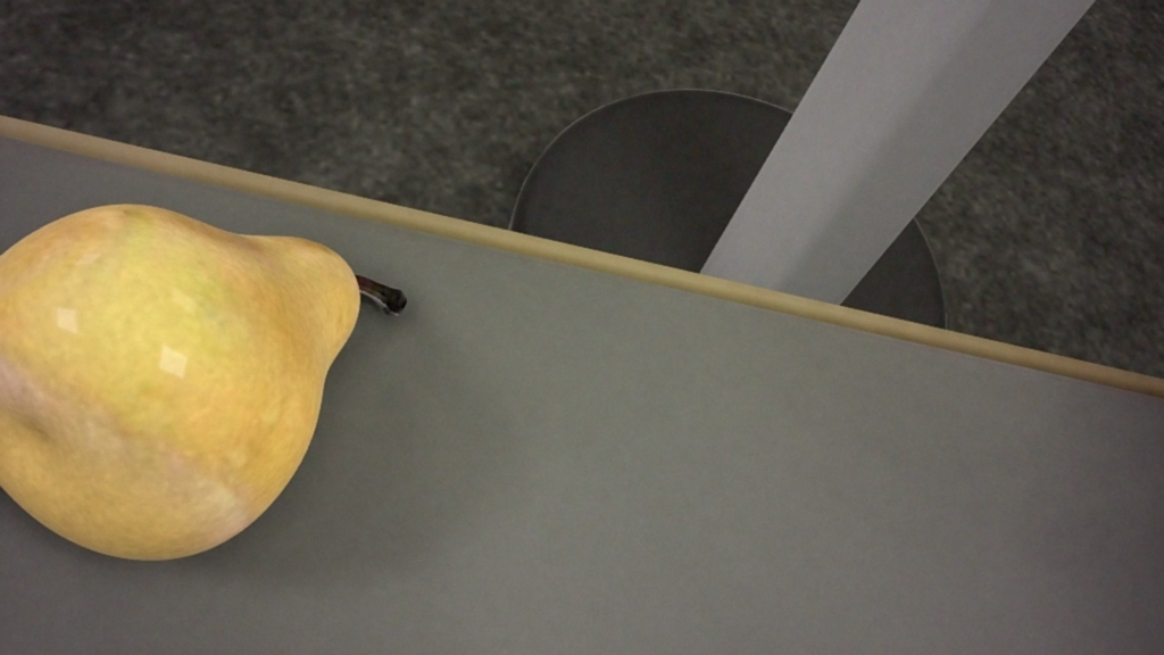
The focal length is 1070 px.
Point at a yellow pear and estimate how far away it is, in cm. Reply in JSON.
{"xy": [169, 445], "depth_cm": 18.4}
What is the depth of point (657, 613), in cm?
25.1
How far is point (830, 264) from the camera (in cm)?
87.5
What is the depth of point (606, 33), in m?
1.46
